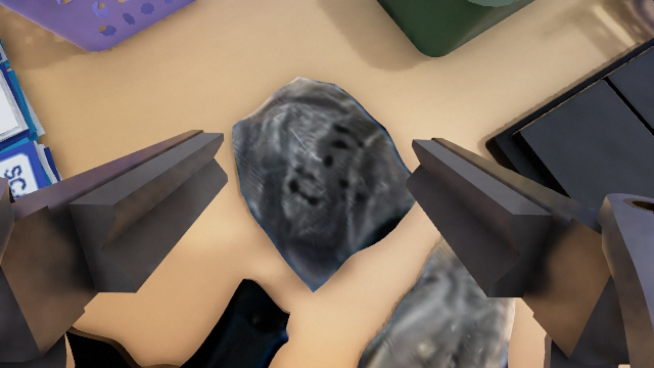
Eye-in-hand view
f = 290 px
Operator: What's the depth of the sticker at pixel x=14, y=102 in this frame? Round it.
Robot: Approximately 16 cm
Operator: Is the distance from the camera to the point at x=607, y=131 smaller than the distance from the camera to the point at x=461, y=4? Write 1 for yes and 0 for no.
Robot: 0
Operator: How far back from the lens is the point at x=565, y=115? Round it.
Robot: Approximately 16 cm
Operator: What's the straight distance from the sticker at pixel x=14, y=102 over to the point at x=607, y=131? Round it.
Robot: Approximately 33 cm
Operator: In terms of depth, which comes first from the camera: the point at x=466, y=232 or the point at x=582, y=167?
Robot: The point at x=466, y=232
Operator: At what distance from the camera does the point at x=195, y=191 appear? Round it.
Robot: Approximately 9 cm
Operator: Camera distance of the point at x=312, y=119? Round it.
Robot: Approximately 15 cm
